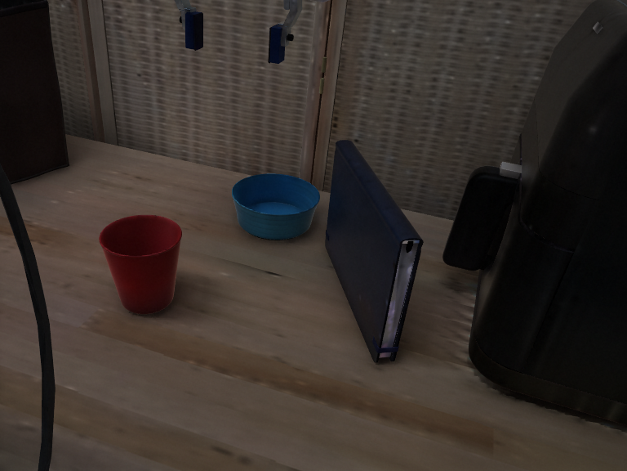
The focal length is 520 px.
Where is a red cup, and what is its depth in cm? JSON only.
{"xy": [140, 257], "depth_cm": 48.5}
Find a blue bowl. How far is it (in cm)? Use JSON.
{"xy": [279, 213], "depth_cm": 73.4}
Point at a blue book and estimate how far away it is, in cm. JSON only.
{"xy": [374, 284], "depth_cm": 49.9}
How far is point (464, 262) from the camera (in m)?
0.584
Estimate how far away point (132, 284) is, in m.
0.508
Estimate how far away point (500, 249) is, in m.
0.498
